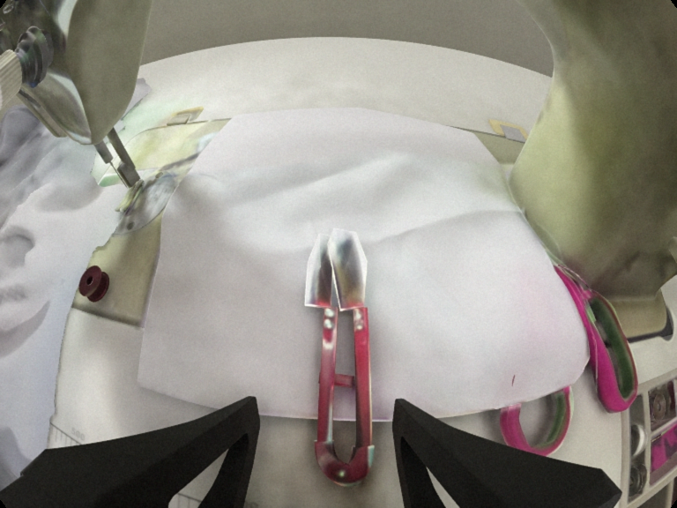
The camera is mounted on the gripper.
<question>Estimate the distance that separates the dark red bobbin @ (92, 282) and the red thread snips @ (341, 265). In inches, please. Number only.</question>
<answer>5.7</answer>
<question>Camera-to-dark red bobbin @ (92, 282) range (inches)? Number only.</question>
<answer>4.9</answer>
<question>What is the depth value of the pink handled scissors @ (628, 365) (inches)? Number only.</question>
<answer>3.7</answer>
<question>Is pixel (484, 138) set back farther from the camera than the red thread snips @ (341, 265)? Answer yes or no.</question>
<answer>yes</answer>
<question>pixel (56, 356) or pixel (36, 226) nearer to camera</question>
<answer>pixel (56, 356)</answer>
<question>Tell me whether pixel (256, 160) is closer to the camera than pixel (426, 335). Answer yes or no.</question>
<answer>no</answer>
